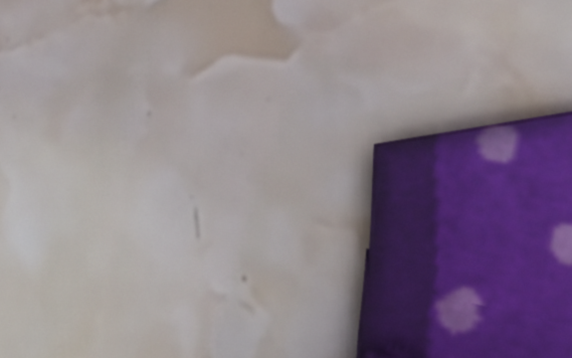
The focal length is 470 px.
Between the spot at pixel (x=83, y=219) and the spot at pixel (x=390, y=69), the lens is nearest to the spot at pixel (x=390, y=69).
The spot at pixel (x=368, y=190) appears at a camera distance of 10.8 cm.
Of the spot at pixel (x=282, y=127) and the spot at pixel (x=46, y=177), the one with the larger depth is the spot at pixel (x=46, y=177).
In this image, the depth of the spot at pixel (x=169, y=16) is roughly 12.9 cm.
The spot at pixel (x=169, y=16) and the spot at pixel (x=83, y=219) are 5.8 cm apart.
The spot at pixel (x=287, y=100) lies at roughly 11.6 cm from the camera.
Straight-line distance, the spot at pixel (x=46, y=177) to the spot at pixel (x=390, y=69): 9.6 cm.
